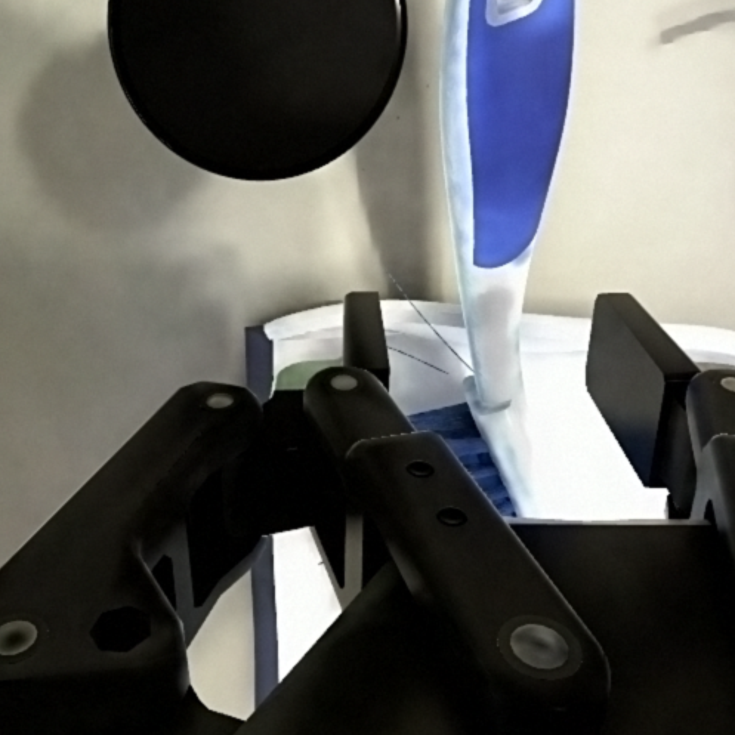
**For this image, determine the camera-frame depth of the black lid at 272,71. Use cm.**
13.0 centimeters.

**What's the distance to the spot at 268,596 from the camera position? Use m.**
0.284 meters.

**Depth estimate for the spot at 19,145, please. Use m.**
0.221 meters.

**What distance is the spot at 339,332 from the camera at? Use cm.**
25.5 centimeters.

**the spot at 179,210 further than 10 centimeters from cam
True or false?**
True.

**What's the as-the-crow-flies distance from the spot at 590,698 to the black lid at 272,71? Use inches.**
4.0 inches.

